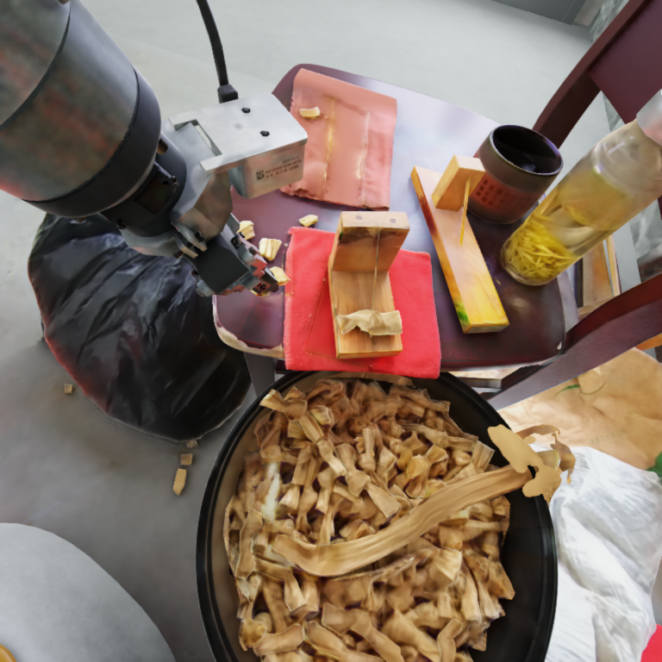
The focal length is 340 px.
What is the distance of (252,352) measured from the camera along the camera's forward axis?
0.32 metres

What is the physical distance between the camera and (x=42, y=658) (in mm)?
334

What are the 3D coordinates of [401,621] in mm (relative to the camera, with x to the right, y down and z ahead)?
(66, 271, 315)

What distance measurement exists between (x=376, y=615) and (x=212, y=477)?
20.9 cm

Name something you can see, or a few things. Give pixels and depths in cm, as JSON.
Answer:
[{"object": "clear glass container", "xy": [633, 180], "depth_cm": 27.0}, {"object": "long wooden plank", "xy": [464, 286], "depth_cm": 35.8}]

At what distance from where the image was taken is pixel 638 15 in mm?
372

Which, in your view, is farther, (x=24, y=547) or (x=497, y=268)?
(x=24, y=547)

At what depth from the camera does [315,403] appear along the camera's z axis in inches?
15.14

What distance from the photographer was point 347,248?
303mm

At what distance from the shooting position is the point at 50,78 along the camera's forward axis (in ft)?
0.31

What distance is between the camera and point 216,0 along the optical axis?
4.528ft

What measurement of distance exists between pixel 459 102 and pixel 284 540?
154.5cm

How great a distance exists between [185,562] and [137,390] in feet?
1.02

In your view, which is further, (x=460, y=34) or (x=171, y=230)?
(x=460, y=34)

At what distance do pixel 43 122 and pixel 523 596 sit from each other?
0.46 metres

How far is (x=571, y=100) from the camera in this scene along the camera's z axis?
45.4cm

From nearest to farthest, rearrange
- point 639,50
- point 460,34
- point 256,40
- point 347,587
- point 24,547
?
point 347,587 < point 639,50 < point 24,547 < point 256,40 < point 460,34

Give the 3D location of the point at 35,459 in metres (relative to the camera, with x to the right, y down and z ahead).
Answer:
(-0.544, 0.236, 0.622)
